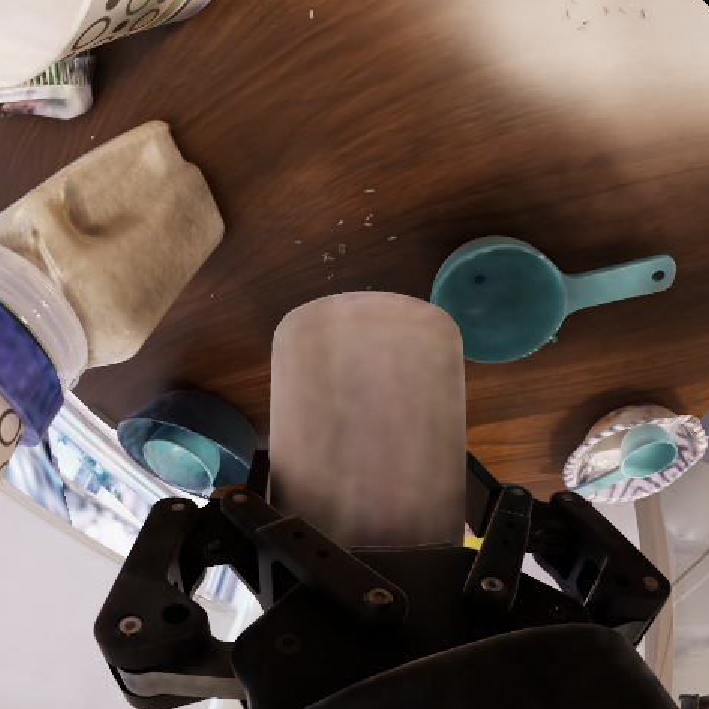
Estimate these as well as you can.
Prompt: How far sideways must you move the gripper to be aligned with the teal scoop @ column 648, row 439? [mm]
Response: right by 261mm

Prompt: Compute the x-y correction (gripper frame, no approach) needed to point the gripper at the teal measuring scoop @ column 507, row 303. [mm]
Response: right by 106mm, then up by 71mm

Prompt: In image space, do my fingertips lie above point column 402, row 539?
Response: yes

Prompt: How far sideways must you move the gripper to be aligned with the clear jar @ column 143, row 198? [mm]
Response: left by 111mm

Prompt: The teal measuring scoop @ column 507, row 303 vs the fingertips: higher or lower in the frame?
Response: higher

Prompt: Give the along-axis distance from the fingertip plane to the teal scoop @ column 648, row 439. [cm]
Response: 5.8cm

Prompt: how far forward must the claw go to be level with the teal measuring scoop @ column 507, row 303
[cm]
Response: 7.5cm

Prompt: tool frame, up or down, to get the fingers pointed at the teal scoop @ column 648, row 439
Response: down

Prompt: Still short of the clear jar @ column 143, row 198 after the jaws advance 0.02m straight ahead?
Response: yes

